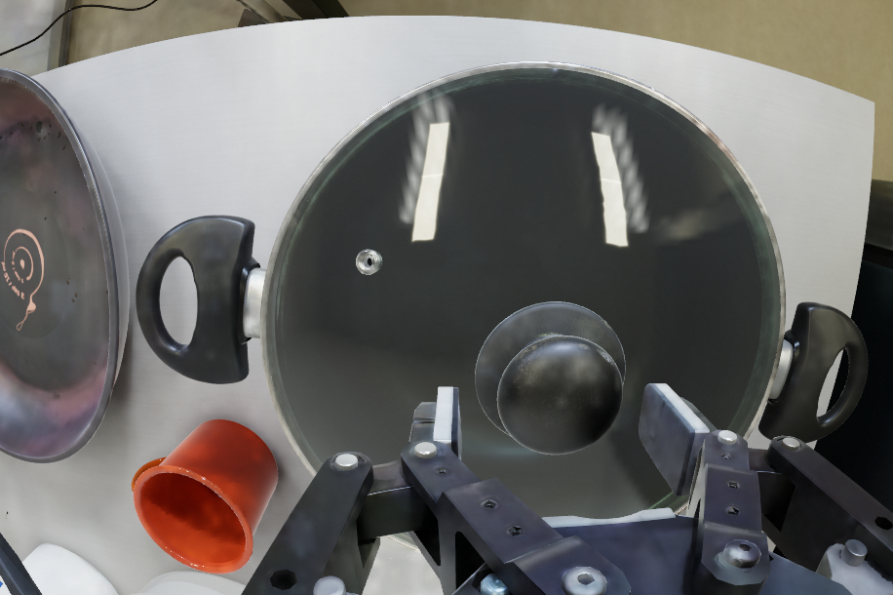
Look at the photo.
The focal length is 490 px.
* **lateral correction for the red mug:** Left 235mm.
* **left/right shift for the black pot near (x=232, y=286):** Left 131mm.
* **up-down alignment to the red mug, tool frame:** Down 160mm.
* **gripper lateral delta to the point at (x=189, y=419):** Left 241mm.
* **gripper line-up move for the point at (x=32, y=131):** Left 367mm, up 144mm.
* **the point at (x=402, y=555) lateral offset from jaws:** Left 79mm.
